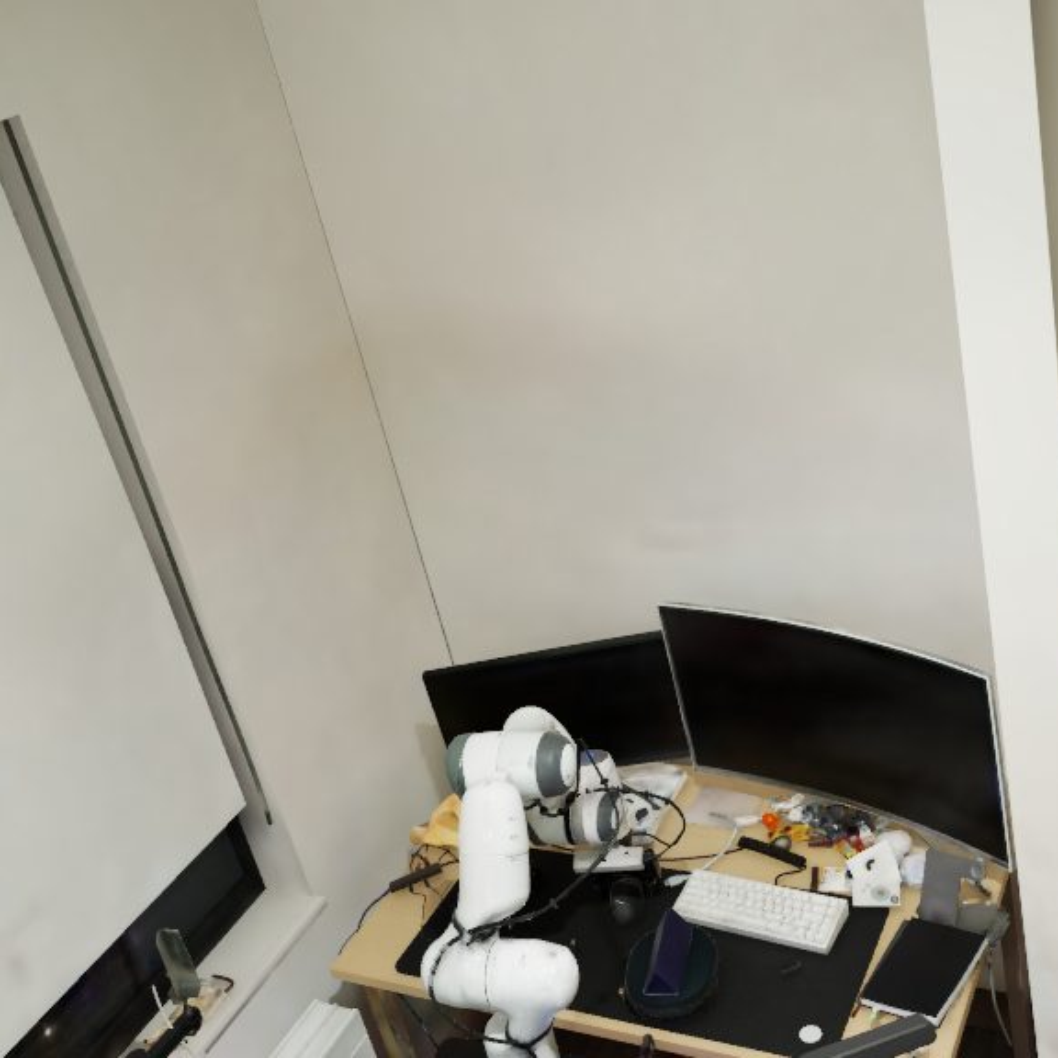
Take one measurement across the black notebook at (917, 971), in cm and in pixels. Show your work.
Actual size ≈ 14.1 cm
Opposite edges: (889, 954), (956, 996)
Size in the image = √((956 − 889)² + (996 − 954)²) = 79 px
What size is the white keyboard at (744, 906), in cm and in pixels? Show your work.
Actual size ≈ 32.2 cm
Opposite edges: (681, 892), (840, 928)
Size in the image = √((840 − 681)² + (928 − 892)²) = 163 px
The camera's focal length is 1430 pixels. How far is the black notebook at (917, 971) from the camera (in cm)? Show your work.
Depth = focal length × actual size ÷ size in the image = 1430 × 14.1 ÷ 79 = 255.2 cm
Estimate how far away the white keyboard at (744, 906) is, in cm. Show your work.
Depth = focal length × actual size ÷ size in the image = 1430 × 32.2 ÷ 163 = 282.5 cm
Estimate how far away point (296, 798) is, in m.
3.025
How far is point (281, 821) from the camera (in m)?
2.998
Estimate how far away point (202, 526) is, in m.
2.768
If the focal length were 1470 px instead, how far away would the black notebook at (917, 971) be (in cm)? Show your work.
Depth = focal length × actual size ÷ size in the image = 1470 × 14.1 ÷ 79 = 262.4 cm
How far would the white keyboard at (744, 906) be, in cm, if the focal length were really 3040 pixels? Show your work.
Depth = focal length × actual size ÷ size in the image = 3040 × 32.2 ÷ 163 = 600.5 cm
